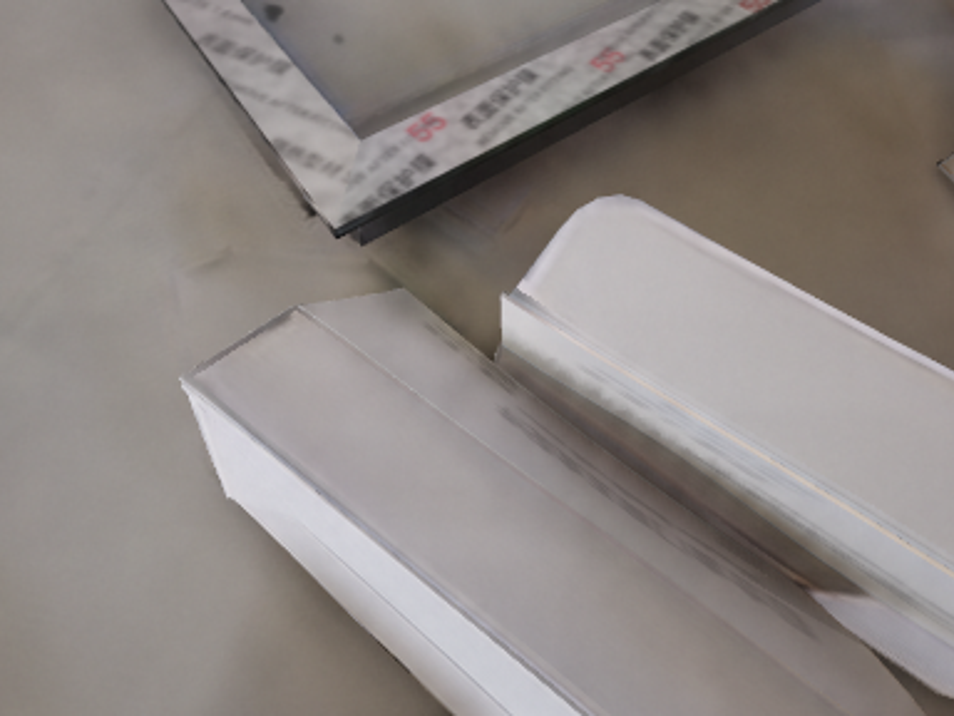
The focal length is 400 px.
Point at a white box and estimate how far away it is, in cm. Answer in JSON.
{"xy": [542, 602], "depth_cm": 9.3}
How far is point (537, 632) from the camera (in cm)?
8.9
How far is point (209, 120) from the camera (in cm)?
28.8
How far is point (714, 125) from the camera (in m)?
0.290
